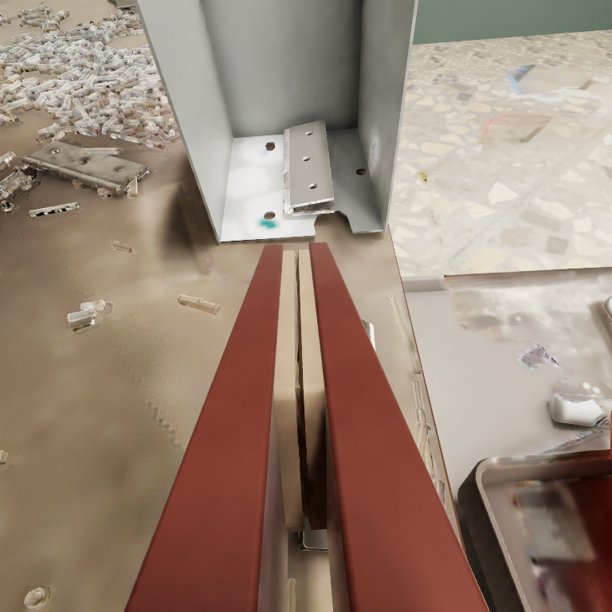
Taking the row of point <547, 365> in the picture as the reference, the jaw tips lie above it.
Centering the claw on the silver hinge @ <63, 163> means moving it 10.6 cm left and 1.1 cm up.
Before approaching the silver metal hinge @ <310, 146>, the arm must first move 0.7 cm right and 1.9 cm up.
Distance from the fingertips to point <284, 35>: 13.2 cm.
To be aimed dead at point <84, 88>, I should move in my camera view up.
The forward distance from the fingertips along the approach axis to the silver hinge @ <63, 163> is 11.7 cm.
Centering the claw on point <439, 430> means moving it 9.9 cm right and 16.6 cm down.
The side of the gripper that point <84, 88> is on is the left.
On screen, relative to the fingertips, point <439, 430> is lower.
